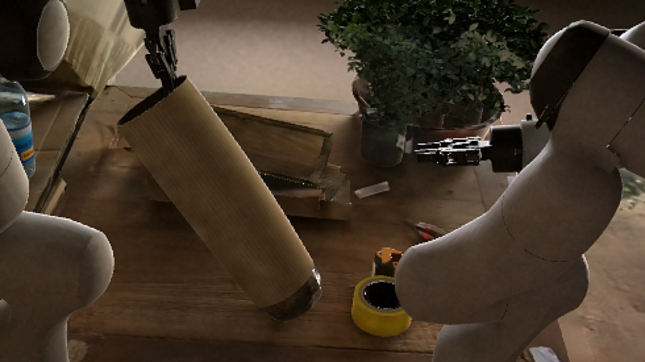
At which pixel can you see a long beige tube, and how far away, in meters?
(245,217), 1.405 meters

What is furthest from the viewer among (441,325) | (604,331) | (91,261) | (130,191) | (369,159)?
(604,331)

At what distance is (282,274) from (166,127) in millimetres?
312

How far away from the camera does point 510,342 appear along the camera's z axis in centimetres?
112.4

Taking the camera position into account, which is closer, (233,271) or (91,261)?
(91,261)

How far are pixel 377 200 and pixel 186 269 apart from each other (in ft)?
1.499

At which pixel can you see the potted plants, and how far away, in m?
[425,87], 1.898 m

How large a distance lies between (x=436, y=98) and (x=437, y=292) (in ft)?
3.086

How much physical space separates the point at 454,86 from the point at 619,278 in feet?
3.762

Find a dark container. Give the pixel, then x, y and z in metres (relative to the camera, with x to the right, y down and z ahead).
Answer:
(388, 138), at (0.147, -0.093, 1.926)

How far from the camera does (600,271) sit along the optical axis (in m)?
2.738

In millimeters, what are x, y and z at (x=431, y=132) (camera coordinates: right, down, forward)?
(244, -109, 1954)

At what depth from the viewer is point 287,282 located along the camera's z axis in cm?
145.0

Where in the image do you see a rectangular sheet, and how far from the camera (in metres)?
(316,177), 1.887 metres

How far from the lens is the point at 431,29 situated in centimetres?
197.9

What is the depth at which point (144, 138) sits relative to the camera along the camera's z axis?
1.335 metres

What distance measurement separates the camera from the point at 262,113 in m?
2.139

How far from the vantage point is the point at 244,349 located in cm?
146.8

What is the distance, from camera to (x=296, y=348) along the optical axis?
4.858 feet

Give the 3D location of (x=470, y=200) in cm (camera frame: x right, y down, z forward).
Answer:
(32.4, 4.3, 189.8)

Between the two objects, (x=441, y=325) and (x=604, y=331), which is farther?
(x=604, y=331)
